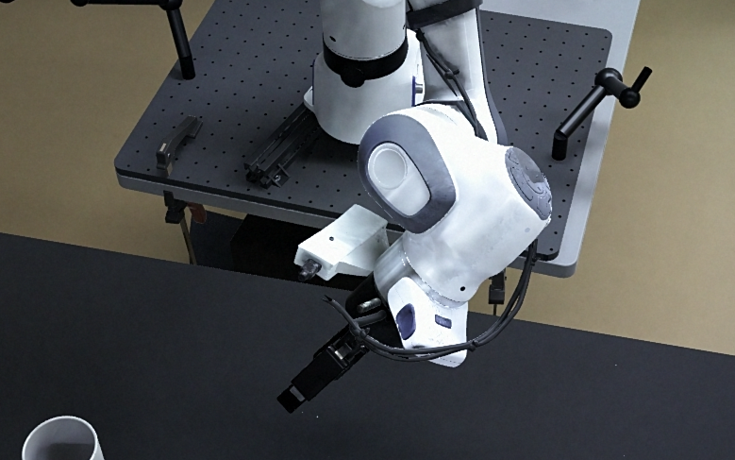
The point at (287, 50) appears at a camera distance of 1.82 m.
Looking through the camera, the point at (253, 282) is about 1.58 m away.
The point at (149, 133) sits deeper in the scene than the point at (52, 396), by 0.23 m.
